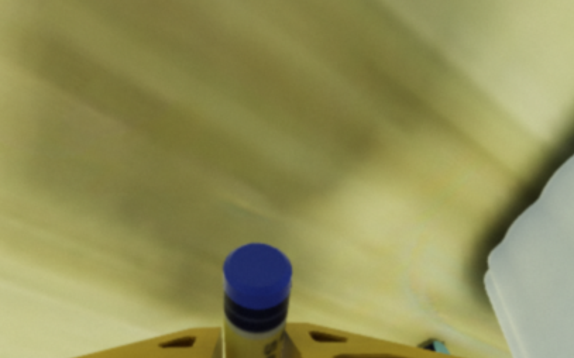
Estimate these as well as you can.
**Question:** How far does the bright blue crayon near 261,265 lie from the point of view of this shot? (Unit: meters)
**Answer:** The depth is 0.060 m.

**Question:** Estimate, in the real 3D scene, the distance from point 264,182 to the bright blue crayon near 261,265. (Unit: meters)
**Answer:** Estimated: 0.061 m.

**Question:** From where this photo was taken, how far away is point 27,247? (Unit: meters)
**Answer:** It's about 0.124 m away.

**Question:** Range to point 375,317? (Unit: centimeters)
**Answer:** Approximately 16.8 cm.

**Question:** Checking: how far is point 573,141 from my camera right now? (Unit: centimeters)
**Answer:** 12.5 cm, roughly.

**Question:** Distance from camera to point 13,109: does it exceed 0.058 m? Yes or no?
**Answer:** yes

